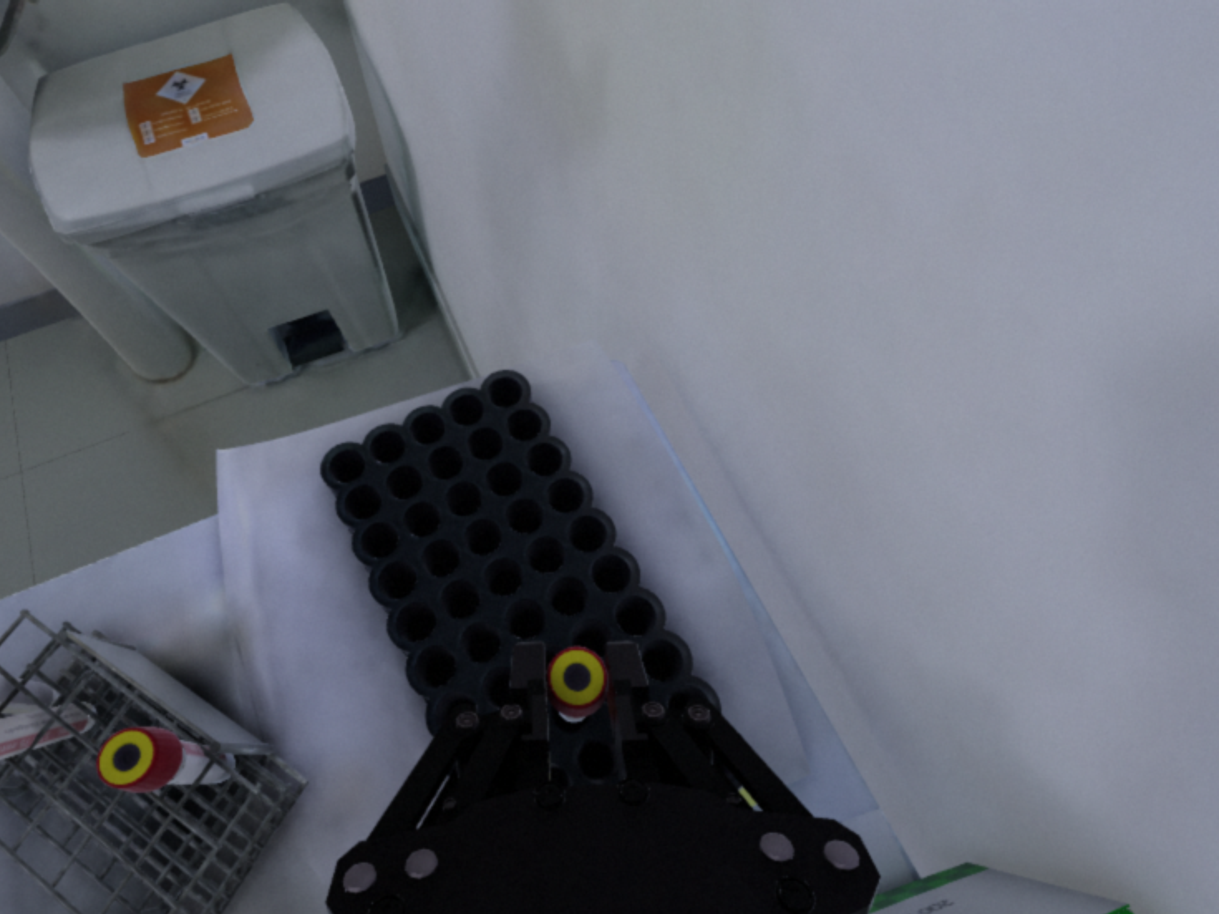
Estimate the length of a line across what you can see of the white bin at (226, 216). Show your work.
Physical size: about 34.6 cm
Opposite edges: (84, 248), (354, 166)
Size in pixels = sqrt((354 - 84)^2 + (248 - 166)^2) = 282 px
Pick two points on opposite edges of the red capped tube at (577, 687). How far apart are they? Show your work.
Physical size: about 1.8 cm
Opposite edges: (577, 646), (577, 718)
Size in pixels = 718 - 646 = 72 px
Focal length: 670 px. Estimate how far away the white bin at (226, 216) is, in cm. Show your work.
Distance from the camera = focal length * physical size / size in pixels = 670 * 34.6 / 282 = 82.2 cm
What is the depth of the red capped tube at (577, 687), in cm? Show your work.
Distance from the camera = focal length * physical size / size in pixels = 670 * 1.8 / 72 = 16.8 cm
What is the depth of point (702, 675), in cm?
25.6
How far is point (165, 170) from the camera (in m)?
0.803
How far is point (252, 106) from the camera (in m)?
0.833
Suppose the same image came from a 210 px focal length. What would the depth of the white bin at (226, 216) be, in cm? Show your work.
Distance from the camera = focal length * physical size / size in pixels = 210 * 34.6 / 282 = 25.8 cm
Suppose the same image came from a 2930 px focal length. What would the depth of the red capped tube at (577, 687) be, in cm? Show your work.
Distance from the camera = focal length * physical size / size in pixels = 2930 * 1.8 / 72 = 73.2 cm
